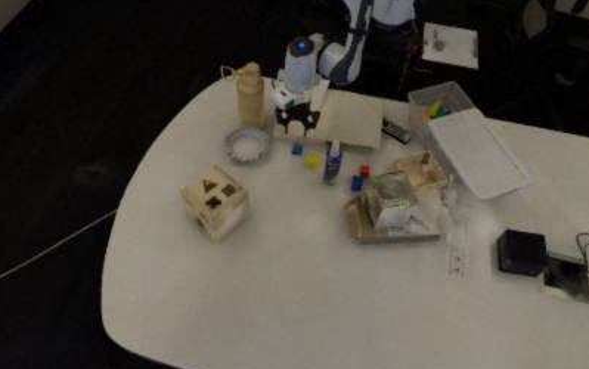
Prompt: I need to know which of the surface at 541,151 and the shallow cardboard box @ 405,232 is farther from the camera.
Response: surface at 541,151

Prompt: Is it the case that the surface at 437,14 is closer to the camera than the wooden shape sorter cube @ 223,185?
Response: Nope

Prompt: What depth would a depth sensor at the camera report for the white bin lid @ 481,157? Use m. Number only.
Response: 1.56

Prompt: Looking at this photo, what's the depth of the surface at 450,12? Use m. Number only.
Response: 1.93

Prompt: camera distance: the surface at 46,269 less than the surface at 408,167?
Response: Nope

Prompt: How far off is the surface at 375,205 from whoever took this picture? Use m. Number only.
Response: 1.41

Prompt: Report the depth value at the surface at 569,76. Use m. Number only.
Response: 2.37

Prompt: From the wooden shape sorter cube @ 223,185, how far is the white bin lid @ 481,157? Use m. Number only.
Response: 0.82

